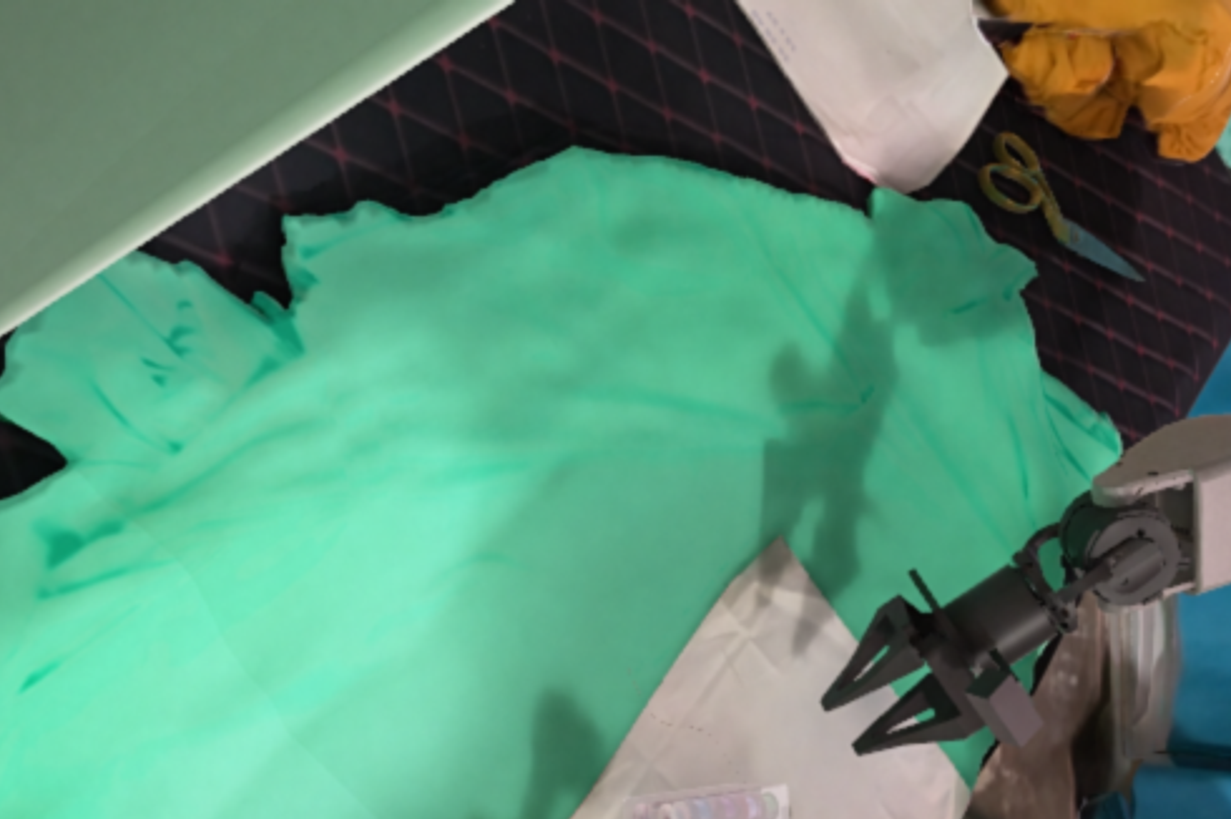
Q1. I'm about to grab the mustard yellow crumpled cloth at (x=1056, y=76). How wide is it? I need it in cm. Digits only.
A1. 9

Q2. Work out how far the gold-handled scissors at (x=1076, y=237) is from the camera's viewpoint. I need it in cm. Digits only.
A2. 138

